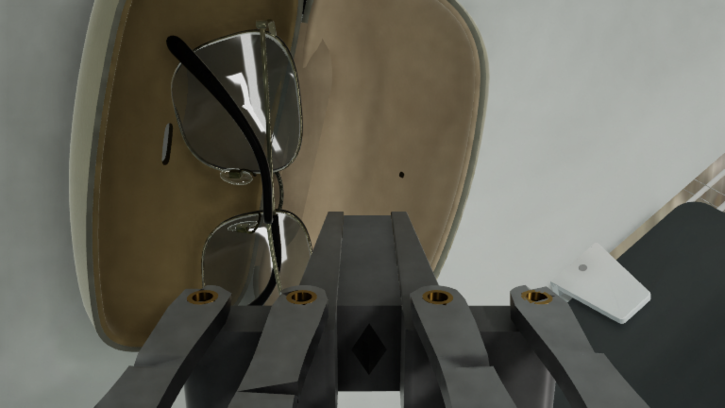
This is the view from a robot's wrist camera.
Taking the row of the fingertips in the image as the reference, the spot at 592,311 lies below it.
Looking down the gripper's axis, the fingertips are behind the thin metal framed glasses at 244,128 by 0.050m.
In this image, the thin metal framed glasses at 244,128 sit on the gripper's left.
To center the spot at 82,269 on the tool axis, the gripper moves 0.098m left and 0.020m down.
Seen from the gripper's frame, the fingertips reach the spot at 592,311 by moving 0.166m right, 0.153m down and 0.247m forward.
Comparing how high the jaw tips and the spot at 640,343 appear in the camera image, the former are higher.
